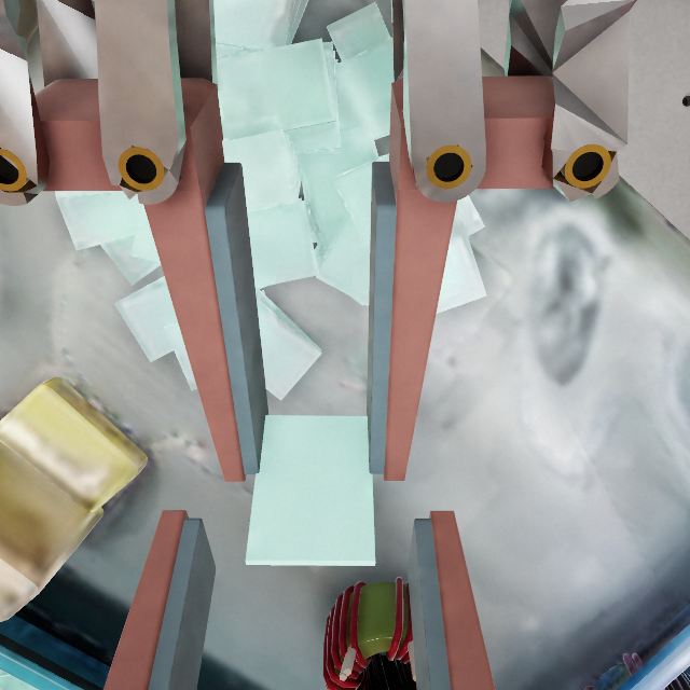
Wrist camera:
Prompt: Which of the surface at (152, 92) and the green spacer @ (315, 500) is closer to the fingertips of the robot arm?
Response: The green spacer @ (315, 500).

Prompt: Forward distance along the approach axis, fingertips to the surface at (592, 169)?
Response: 0.6 inches.

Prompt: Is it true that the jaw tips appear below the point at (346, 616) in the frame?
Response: No.

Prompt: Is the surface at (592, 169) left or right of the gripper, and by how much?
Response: Right: 1.6 inches.

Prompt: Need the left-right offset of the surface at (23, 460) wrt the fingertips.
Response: Left: 4.3 inches.

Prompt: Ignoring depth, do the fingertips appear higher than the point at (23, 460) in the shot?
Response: No.

